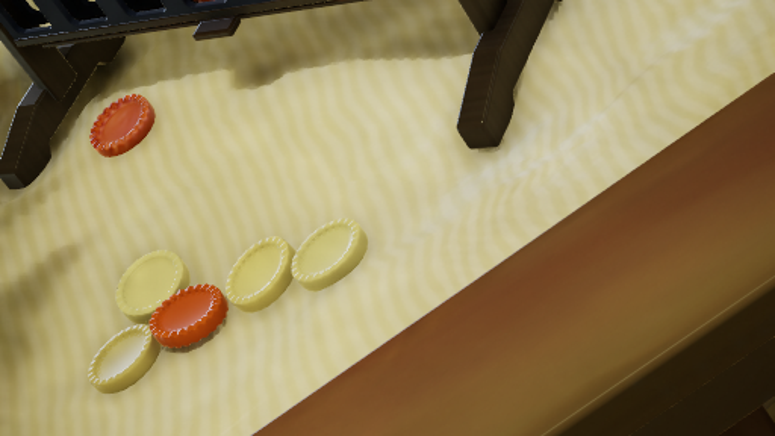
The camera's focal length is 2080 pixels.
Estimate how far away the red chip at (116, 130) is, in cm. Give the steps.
Actual span ≈ 3.2 cm
Edge pixels: (97, 150), (147, 100)
Span in the image = √((147 − 97)² + (150 − 100)²) = 71 px
Distance = focal length × actual span / span in the image = 2080 × 3.2 / 71 = 93.7 cm
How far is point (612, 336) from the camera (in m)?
0.56
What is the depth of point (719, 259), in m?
0.56
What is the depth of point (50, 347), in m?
0.86
